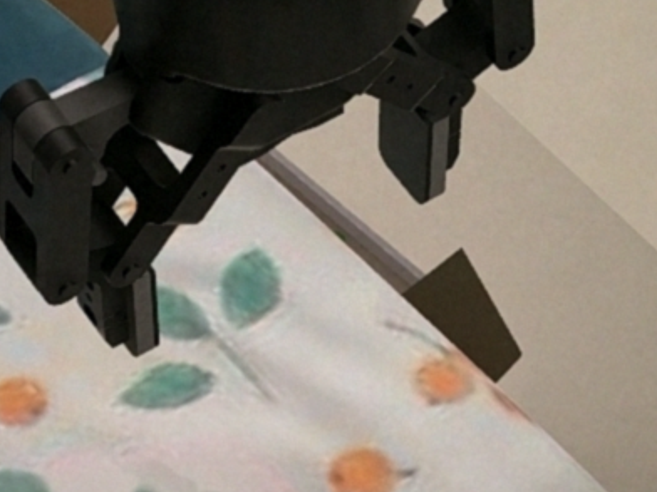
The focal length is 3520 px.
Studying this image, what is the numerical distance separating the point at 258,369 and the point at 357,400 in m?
0.037

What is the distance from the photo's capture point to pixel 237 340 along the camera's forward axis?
1.260 m

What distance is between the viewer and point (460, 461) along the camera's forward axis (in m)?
1.235

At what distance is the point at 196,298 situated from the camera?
1.269m

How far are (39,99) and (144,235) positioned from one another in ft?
0.176

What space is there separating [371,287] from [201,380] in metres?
0.074

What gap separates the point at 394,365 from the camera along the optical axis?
4.122 feet

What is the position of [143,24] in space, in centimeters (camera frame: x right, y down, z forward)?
(-4.2, -5.1, 80.7)

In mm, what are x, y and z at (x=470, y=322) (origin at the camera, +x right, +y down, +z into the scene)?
(74, 40, 1845)

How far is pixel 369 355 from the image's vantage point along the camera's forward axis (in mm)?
1259

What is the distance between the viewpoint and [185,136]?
840 millimetres

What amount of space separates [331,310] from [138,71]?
1.480 feet

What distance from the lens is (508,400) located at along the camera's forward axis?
1.254m

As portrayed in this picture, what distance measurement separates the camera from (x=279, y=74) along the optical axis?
2.630 feet

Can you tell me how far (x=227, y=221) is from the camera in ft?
4.231

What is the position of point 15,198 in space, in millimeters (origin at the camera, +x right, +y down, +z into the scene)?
(-75, -11, 843)
